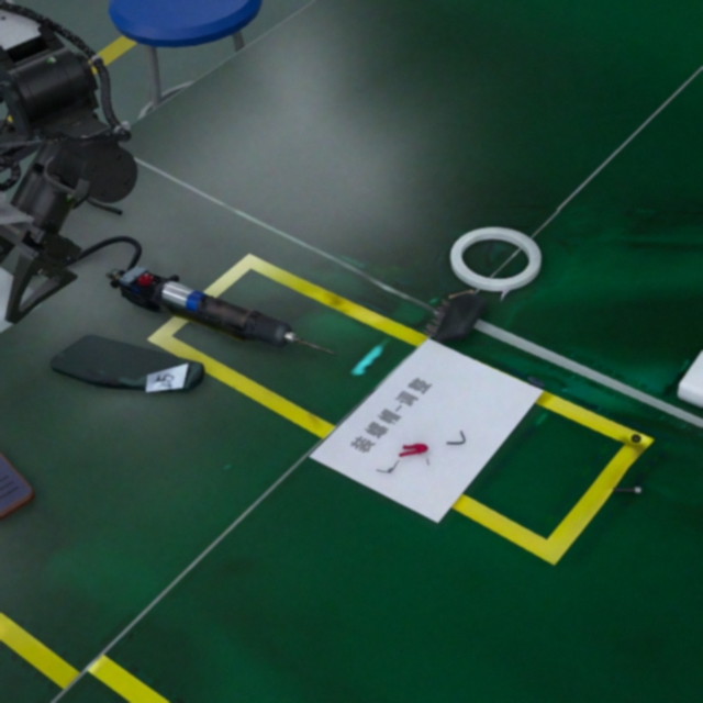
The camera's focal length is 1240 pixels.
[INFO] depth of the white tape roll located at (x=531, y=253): 4.8 feet
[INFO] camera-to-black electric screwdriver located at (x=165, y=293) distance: 4.6 feet
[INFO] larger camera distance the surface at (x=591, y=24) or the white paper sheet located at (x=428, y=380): the surface at (x=591, y=24)
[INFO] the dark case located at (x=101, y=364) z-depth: 4.5 feet
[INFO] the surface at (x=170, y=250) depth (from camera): 5.0 feet
